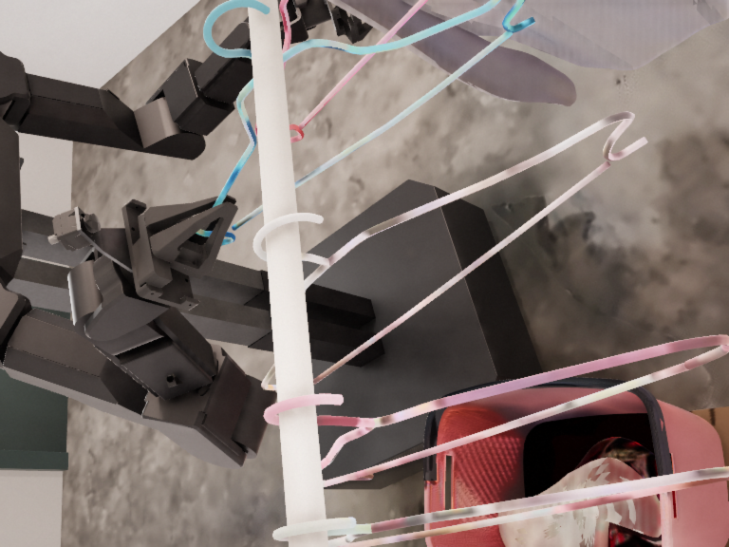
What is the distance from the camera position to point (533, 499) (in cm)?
43.6

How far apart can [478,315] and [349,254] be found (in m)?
0.43

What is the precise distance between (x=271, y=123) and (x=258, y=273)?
3.692 ft

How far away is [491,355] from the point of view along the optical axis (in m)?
1.60

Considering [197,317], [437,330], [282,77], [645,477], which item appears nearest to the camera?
[282,77]

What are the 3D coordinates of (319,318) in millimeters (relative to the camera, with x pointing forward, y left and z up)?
(1768, 104, -104)

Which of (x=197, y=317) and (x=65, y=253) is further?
(x=197, y=317)

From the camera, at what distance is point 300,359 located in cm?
43.5

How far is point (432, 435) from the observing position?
1.28m

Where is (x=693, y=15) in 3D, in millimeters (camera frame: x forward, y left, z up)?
(1014, -435, 341)

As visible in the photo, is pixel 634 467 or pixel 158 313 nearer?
pixel 158 313

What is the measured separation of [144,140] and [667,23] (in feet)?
2.92

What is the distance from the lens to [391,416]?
48.8 centimetres

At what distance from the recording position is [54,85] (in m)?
1.24

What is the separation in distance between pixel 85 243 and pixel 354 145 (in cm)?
24.5

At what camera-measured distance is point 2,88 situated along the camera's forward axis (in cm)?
115.2

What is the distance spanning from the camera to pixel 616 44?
1.05 meters
